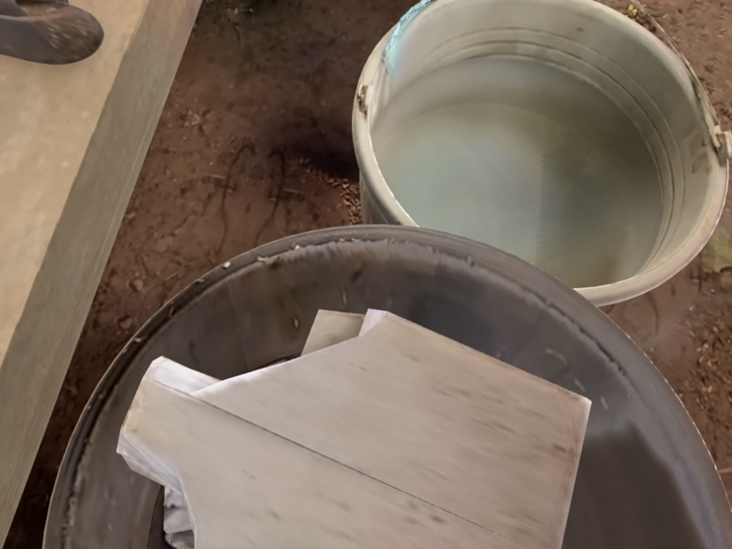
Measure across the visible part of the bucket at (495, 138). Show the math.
Real size ≈ 31.8 cm
Edge pixels: (369, 55), (727, 182)
Size in pixels = √((727 − 369)² + (182 − 55)²) = 380 px
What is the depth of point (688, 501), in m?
0.468
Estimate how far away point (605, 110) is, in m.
0.756
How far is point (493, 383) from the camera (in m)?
0.428
